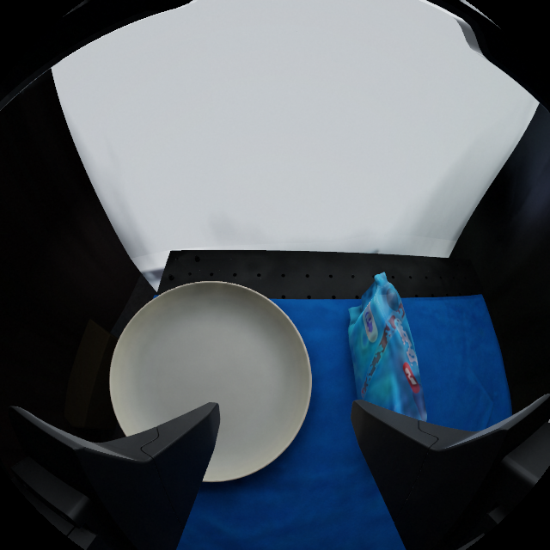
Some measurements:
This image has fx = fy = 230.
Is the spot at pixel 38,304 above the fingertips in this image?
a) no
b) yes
b)
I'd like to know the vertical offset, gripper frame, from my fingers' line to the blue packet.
Up 7 mm
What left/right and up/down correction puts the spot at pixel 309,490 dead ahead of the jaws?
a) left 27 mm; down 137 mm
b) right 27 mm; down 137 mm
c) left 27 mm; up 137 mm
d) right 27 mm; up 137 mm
b)
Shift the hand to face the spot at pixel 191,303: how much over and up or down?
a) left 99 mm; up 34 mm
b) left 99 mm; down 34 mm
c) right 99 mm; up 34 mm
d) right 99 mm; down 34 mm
a)
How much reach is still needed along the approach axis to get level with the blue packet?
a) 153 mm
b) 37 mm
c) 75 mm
c)
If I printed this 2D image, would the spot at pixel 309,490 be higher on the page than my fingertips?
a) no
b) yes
a)
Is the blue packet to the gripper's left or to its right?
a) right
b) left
a)
